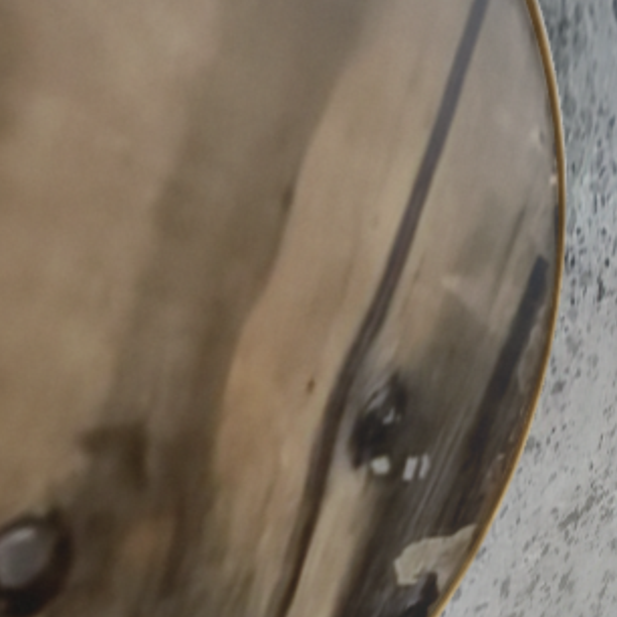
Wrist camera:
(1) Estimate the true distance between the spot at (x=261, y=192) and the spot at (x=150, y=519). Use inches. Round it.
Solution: distance from the spot at (x=261, y=192) to the spot at (x=150, y=519) is roughly 3 inches
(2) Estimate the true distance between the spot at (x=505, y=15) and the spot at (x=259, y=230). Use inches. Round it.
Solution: distance from the spot at (x=505, y=15) to the spot at (x=259, y=230) is roughly 5 inches
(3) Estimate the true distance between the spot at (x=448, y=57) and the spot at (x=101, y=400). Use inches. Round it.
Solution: distance from the spot at (x=448, y=57) to the spot at (x=101, y=400) is roughly 6 inches
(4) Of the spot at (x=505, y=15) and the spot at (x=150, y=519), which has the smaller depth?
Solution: The spot at (x=505, y=15) and the spot at (x=150, y=519) differ in depth, and the closer of them is the spot at (x=150, y=519).
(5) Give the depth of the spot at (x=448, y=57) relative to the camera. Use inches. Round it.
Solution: Seen from the camera, the spot at (x=448, y=57) lies at a depth of 9 inches.
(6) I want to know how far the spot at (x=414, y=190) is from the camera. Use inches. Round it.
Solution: The distance between the lens and the spot at (x=414, y=190) is 9 inches.
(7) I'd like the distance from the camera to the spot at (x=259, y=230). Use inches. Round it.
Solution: Relative to the camera, the spot at (x=259, y=230) sits at a depth of 7 inches.
